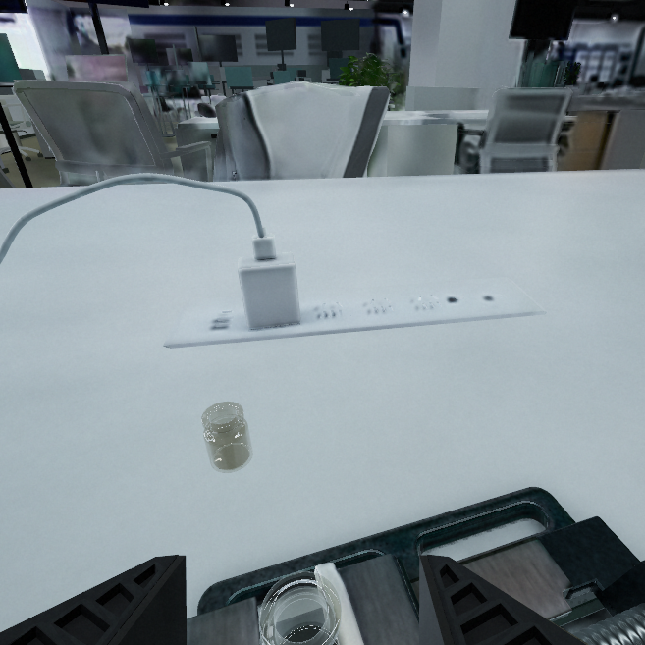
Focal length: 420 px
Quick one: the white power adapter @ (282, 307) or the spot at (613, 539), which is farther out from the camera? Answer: white power adapter @ (282, 307)
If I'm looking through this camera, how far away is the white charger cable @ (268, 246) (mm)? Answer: 307
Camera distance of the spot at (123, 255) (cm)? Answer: 49.2
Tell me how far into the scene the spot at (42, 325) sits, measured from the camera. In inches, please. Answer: 13.9
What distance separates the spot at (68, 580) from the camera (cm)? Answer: 16.8
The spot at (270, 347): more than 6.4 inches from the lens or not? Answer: yes
